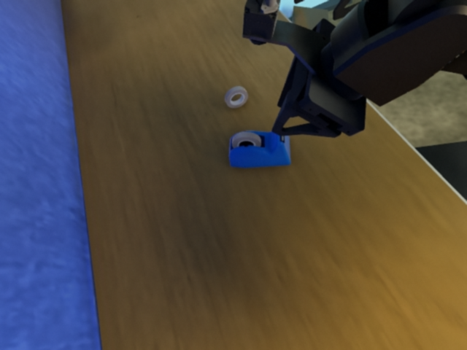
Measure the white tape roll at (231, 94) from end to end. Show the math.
True span ≈ 4.3 cm
Edges: (226, 102), (246, 91)
Apparent span = √((246 - 226)² + (102 - 91)²) = 23 px
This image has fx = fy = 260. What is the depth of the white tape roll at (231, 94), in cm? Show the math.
Depth = focal length × true span / apparent span = 260 × 4.3 / 23 = 48.6 cm
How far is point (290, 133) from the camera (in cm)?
30.7
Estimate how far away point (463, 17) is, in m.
0.146
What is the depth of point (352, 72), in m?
0.197
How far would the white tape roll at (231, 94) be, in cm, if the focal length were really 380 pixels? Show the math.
Depth = focal length × true span / apparent span = 380 × 4.3 / 23 = 71.0 cm
